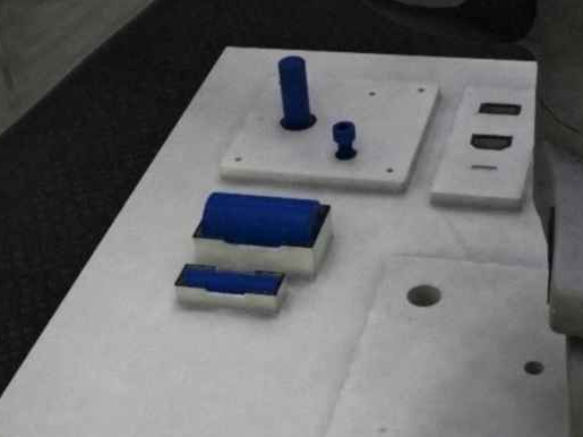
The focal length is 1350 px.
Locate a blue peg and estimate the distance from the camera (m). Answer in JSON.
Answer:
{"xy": [297, 69], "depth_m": 0.788}

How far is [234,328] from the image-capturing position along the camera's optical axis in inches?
26.55

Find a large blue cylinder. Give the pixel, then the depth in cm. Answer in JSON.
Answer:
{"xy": [222, 216], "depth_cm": 70.5}

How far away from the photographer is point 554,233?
1.396 ft

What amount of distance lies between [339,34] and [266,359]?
347 millimetres

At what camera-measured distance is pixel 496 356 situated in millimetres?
619

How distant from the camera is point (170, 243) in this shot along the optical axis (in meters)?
0.74

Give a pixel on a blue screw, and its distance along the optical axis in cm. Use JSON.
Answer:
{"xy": [342, 130], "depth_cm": 76.7}

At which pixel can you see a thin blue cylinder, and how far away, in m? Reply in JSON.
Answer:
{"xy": [194, 279], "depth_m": 0.688}

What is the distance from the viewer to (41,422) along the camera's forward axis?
0.63 m

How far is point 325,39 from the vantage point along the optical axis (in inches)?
36.73

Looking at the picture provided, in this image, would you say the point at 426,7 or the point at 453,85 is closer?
the point at 426,7

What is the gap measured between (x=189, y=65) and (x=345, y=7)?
0.13m

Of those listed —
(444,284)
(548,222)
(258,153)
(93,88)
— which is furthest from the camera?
(93,88)

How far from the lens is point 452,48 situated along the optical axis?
905mm

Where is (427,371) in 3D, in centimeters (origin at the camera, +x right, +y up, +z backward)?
(6.2, -7.0, -61.5)

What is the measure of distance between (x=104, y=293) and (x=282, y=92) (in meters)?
0.17

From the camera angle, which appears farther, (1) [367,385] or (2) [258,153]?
(2) [258,153]

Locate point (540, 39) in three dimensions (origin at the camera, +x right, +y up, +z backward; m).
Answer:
(0.080, 0.058, -0.436)

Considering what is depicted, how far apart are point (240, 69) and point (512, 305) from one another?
316 mm

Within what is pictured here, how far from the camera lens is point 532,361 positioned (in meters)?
0.61
